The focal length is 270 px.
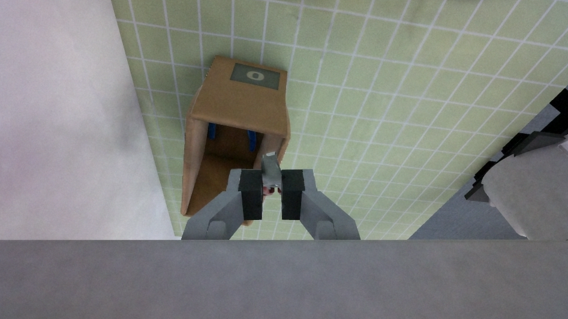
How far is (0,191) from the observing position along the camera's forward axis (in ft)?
0.627

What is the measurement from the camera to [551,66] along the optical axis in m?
0.357

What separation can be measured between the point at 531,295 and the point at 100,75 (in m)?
0.375

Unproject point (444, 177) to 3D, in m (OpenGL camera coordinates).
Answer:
(0.304, -0.033, -0.519)

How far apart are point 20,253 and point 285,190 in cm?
8.4

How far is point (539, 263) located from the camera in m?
0.075

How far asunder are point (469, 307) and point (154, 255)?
0.080m

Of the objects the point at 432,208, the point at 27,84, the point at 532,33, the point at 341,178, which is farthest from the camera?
the point at 432,208

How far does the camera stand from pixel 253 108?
27.8cm

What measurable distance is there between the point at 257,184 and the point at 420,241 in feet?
0.204

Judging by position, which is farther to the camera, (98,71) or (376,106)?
(376,106)

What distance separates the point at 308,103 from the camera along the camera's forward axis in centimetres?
39.8

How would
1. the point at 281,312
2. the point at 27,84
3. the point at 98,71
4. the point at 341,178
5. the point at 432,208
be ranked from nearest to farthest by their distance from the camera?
the point at 281,312, the point at 27,84, the point at 98,71, the point at 341,178, the point at 432,208

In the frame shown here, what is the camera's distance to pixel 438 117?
417 millimetres

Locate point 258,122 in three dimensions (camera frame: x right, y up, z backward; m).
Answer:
(-0.026, 0.038, -0.268)

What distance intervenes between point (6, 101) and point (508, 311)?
29.4cm

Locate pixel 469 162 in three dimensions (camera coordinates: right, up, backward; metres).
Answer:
(0.331, -0.005, -0.489)

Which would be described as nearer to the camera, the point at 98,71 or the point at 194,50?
the point at 98,71

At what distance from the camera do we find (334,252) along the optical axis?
0.076m

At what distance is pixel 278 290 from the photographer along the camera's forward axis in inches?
2.62

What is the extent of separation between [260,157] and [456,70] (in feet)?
0.970

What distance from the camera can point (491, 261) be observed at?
7.5 cm

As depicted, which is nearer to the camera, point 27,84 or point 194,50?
point 27,84
